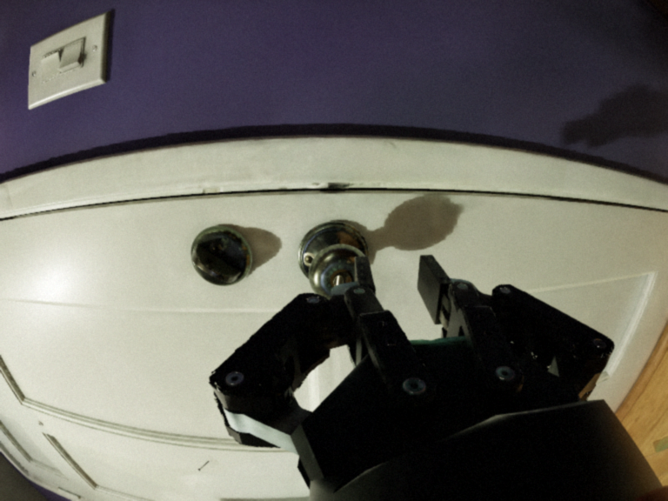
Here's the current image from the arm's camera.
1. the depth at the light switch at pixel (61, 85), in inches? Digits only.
7.9
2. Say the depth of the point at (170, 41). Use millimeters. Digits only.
212
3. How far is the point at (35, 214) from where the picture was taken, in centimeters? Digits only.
25.4
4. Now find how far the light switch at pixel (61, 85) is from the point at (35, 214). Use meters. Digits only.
0.161
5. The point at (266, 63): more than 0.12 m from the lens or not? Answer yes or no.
Yes
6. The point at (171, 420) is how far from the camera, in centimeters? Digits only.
40.4
